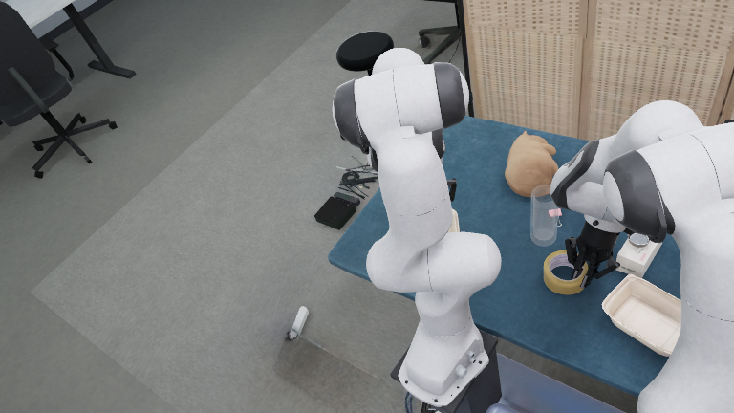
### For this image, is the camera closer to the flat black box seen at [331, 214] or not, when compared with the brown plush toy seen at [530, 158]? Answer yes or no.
No

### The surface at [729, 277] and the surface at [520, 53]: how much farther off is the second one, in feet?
4.8

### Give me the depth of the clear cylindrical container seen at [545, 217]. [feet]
4.2

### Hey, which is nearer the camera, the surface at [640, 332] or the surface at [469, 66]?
surface at [640, 332]

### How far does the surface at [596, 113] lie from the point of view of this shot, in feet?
7.0

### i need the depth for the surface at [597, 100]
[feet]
6.8

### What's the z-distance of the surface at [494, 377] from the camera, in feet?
4.5

